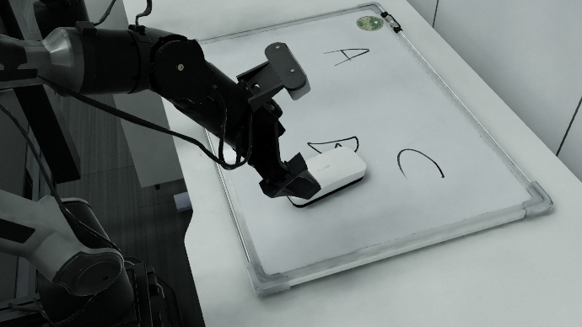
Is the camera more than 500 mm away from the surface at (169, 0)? yes
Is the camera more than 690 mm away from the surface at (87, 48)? no
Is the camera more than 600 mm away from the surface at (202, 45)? yes
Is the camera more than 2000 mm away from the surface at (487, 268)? no
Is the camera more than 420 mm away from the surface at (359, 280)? yes
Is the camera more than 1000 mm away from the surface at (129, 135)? yes
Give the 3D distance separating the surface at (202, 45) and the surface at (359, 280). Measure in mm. That's roughly 594 mm.
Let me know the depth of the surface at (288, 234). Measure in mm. It's 795 mm away.
